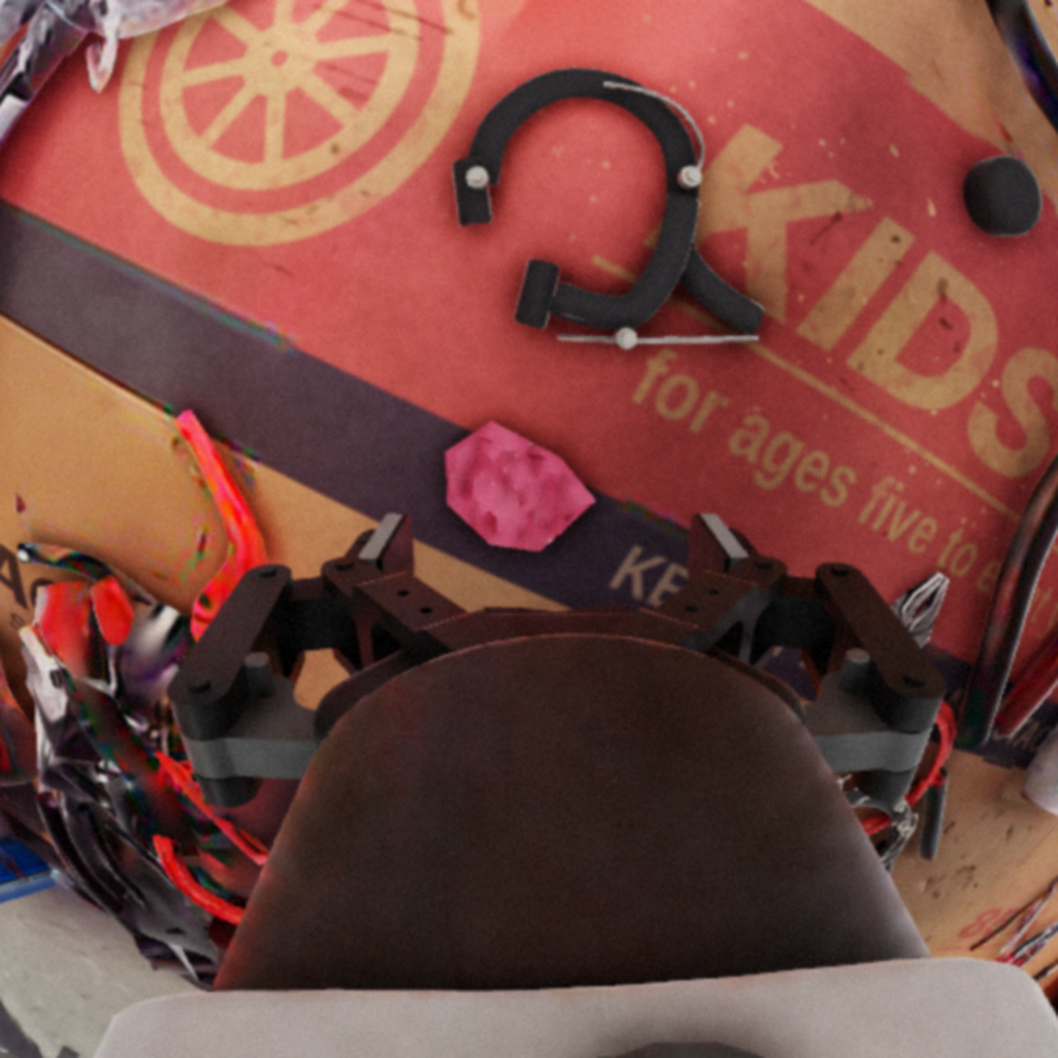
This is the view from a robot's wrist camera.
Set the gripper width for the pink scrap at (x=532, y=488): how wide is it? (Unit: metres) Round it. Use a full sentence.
To grasp the pink scrap at (x=532, y=488), the gripper must open about 0.05 metres.

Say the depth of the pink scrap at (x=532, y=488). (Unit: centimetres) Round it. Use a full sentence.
Measured from the camera, the pink scrap at (x=532, y=488) is 25 centimetres away.

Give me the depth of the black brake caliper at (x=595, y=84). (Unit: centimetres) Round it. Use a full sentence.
Seen from the camera, the black brake caliper at (x=595, y=84) lies at a depth of 21 centimetres.

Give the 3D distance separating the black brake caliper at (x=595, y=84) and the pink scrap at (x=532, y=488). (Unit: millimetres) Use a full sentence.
In the real scene, the black brake caliper at (x=595, y=84) and the pink scrap at (x=532, y=488) are separated by 161 millimetres, point to point.

